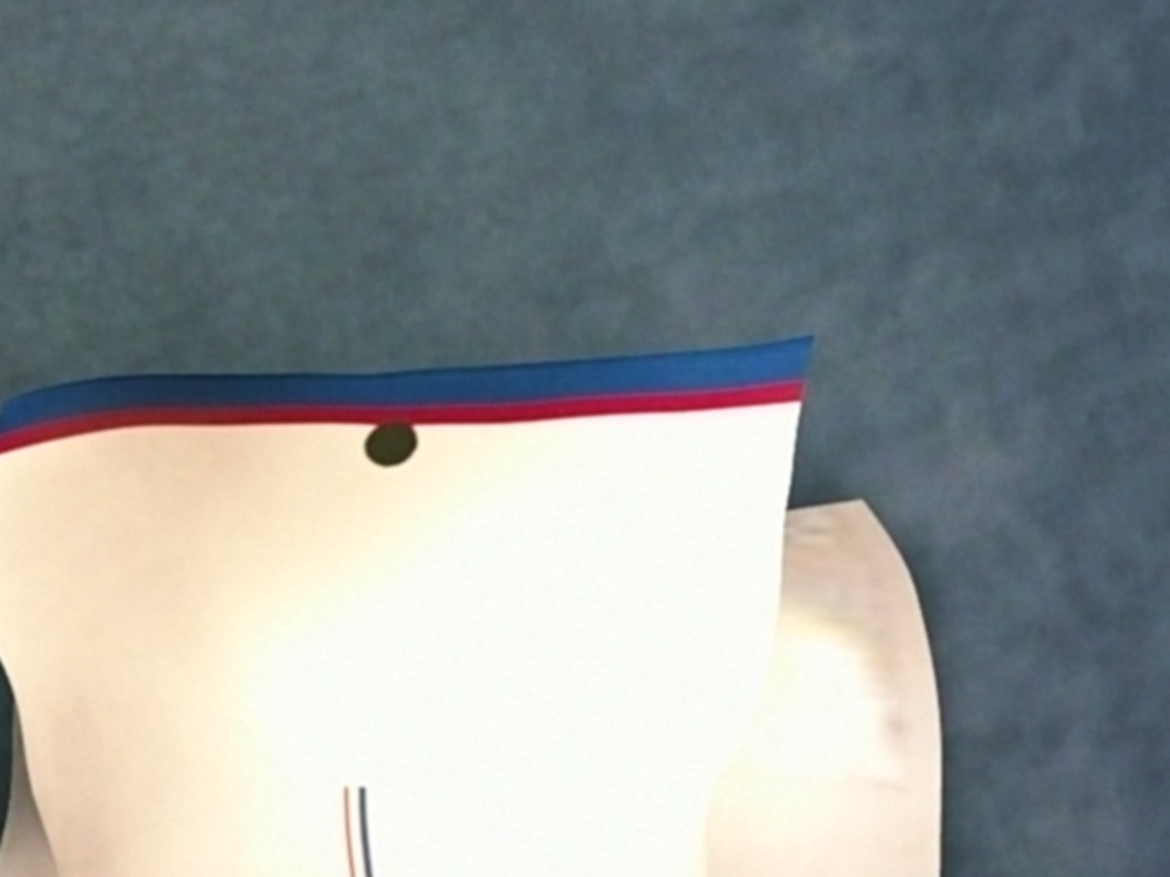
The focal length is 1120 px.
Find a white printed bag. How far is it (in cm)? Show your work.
Position in the image: (355, 752)
Endpoints: (32, 790), (711, 790)
Apparent size = 711 - 32 = 679 px
Physical size ~ 9.6 cm
Distance from the camera = focal length * physical size / apparent size = 1120 * 9.6 / 679 = 15.8 cm
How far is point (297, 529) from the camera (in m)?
0.158
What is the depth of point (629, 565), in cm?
15.6
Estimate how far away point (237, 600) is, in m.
0.154
